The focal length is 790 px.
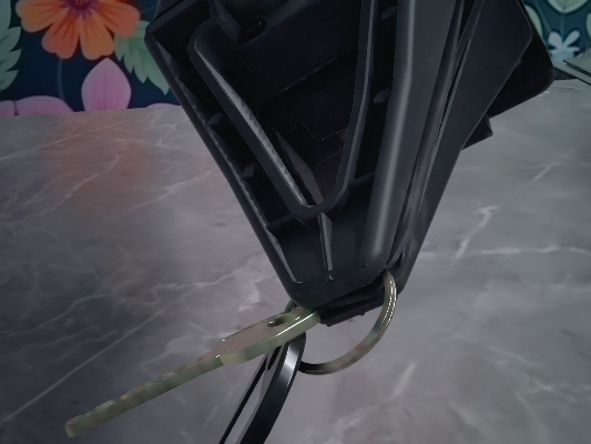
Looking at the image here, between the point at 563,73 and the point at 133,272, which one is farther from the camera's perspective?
the point at 563,73

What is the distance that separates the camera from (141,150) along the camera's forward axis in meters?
0.46

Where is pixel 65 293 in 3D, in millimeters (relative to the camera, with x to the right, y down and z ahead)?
(-91, 28, 312)

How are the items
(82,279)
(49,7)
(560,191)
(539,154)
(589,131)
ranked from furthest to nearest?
(49,7)
(589,131)
(539,154)
(560,191)
(82,279)

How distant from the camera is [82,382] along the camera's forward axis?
0.855 ft

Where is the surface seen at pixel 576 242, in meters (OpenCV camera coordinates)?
(0.124, 0.009, 0.354)

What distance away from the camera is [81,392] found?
0.839ft

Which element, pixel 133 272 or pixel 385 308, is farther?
pixel 133 272

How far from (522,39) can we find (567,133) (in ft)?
1.15

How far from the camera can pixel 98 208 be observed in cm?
38.7

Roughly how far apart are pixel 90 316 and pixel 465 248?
16.2 cm

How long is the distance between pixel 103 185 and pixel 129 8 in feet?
0.73

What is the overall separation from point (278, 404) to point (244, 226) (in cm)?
26.8

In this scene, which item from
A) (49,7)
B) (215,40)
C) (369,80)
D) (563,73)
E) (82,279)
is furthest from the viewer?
(563,73)

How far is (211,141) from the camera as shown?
0.14 m

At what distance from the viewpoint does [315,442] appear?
0.771ft

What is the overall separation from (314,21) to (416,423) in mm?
141

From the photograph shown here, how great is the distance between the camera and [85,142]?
1.553 ft

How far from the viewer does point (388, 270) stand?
4.46 inches

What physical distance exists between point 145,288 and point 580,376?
0.17 meters

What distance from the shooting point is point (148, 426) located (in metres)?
0.24

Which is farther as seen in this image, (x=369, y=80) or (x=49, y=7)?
(x=49, y=7)

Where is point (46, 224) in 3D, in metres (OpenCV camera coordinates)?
(-0.117, 0.001, 0.369)
